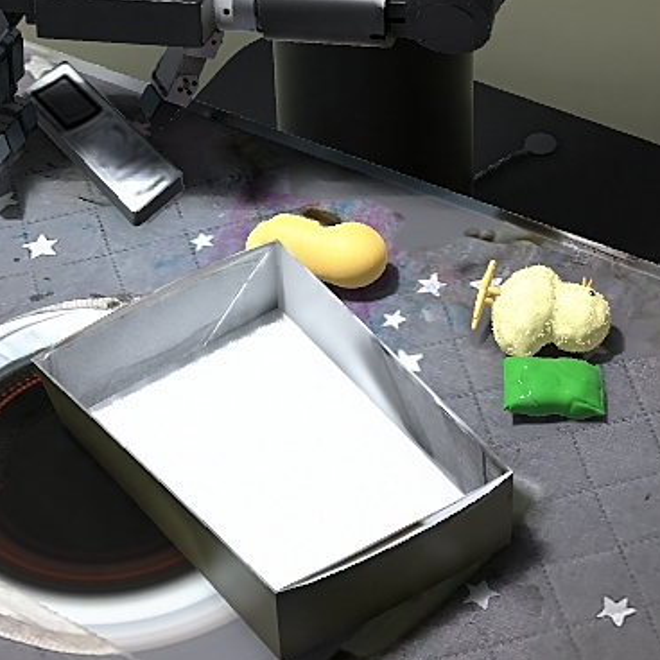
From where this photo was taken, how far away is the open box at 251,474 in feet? 7.2
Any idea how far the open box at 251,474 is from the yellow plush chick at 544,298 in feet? 0.8
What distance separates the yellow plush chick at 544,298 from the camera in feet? 7.4
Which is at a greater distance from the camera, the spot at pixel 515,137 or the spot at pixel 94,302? spot at pixel 515,137
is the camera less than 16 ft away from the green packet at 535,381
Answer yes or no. yes
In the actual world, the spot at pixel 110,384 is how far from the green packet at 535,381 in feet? 0.9
